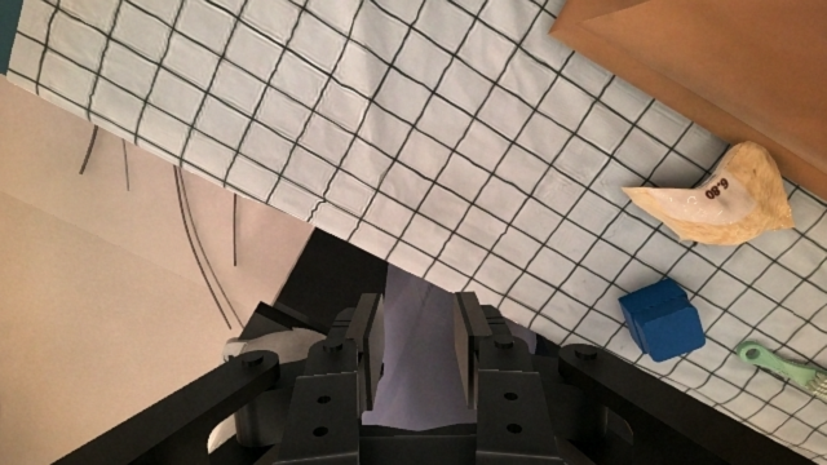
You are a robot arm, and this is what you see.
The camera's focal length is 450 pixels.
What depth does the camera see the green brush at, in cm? 54.6 cm or so.
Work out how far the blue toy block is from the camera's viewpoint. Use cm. It's 46.8 cm away.
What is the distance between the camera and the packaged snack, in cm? Close to 43.2 cm.
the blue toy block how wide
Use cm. Close to 8.0 cm.
